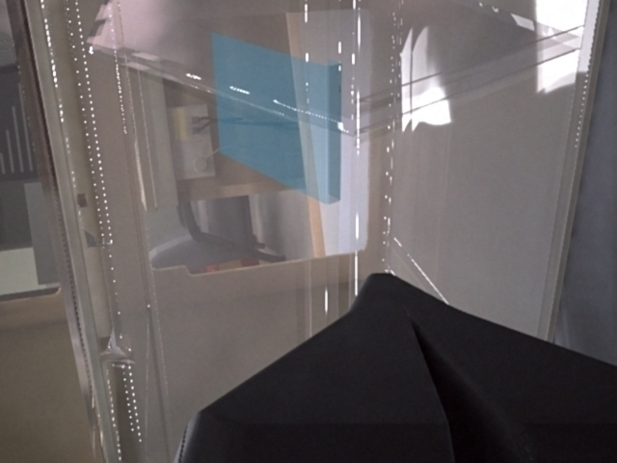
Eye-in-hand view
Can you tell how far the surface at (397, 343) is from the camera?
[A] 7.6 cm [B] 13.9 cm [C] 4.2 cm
[A]
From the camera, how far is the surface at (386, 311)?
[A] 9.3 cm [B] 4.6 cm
[A]
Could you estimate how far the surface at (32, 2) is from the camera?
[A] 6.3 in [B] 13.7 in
[A]
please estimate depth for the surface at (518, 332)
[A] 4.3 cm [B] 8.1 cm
[B]
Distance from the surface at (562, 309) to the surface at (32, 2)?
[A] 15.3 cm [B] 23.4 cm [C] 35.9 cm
[A]
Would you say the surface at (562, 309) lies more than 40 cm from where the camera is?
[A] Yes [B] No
[B]
